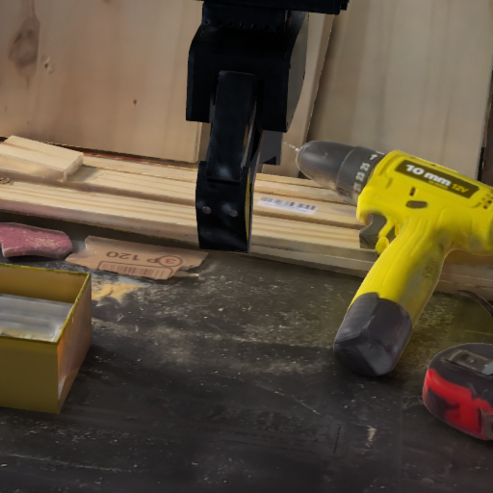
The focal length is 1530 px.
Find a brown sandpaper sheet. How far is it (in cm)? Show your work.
Pixel: (131, 253)
Endpoints: (78, 252), (189, 267)
Apparent size = √((189 - 78)² + (267 - 252)²) = 112 px
Physical size ≈ 8.3 cm
Distance from the camera = focal length × physical size / apparent size = 1530 × 8.3 / 112 = 113.4 cm
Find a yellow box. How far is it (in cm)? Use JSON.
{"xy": [31, 372], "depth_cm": 91.1}
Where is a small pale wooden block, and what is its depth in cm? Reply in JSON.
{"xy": [39, 158], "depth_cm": 114.1}
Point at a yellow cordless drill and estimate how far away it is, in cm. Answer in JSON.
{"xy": [399, 192], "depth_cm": 106.7}
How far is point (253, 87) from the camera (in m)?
0.791
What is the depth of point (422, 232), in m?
1.034
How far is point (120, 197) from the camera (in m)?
1.126
